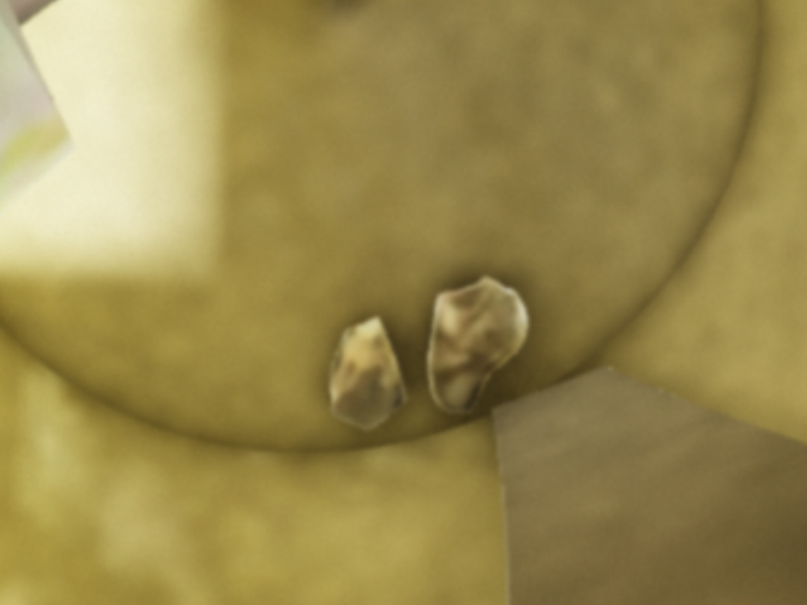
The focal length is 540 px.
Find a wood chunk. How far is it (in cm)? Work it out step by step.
Position in the image: (368, 370)
Edge pixels: (331, 387), (398, 364)
Apparent size = √((398 - 331)² + (387 - 364)²) = 71 px
True size ≈ 2.0 cm
Distance = focal length · true size / apparent size = 540 · 2.0 / 71 = 15.2 cm
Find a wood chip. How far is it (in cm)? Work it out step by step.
Position in the image: (486, 342)
Edge pixels: (432, 339), (516, 351)
Apparent size = √((516 - 432)² + (351 - 339)²) = 85 px
True size ≈ 2.4 cm
Distance = focal length · true size / apparent size = 540 · 2.4 / 85 = 15.2 cm
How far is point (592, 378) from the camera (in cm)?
14.4
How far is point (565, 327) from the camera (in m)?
0.157
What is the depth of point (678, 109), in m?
0.130
